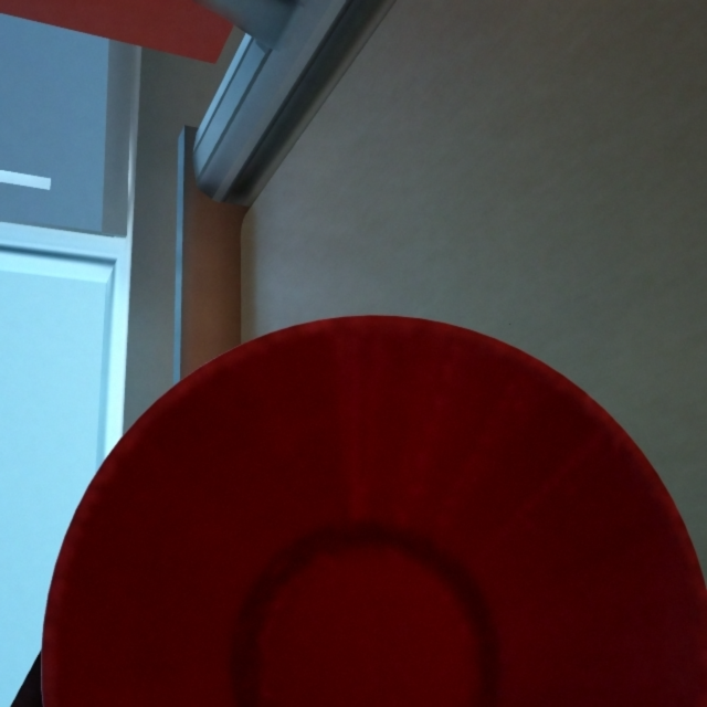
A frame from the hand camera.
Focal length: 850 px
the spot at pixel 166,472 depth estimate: 11.6 centimetres.
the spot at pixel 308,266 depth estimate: 72.0 centimetres.
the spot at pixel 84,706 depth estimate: 9.9 centimetres.
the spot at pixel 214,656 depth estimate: 15.5 centimetres.
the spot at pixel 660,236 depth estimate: 35.0 centimetres.
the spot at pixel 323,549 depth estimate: 17.8 centimetres.
